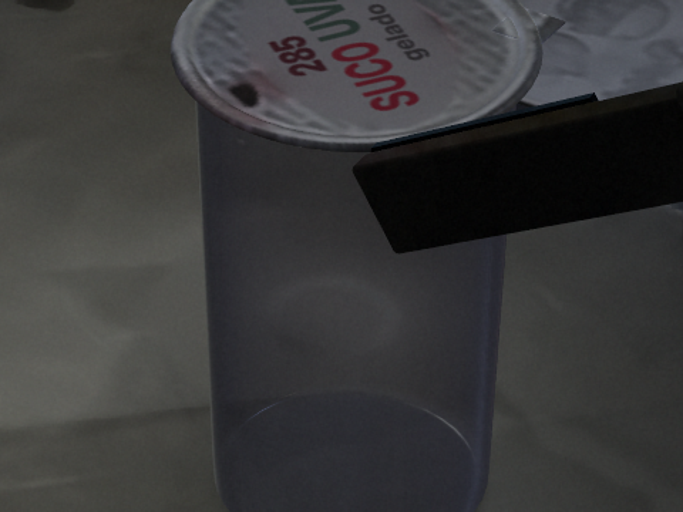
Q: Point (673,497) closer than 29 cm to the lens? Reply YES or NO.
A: NO
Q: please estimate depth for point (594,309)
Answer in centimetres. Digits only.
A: 75.5
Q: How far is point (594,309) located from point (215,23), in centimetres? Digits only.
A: 15.4
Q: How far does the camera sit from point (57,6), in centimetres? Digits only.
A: 86.4
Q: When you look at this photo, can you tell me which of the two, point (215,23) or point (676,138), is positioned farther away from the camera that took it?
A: point (215,23)
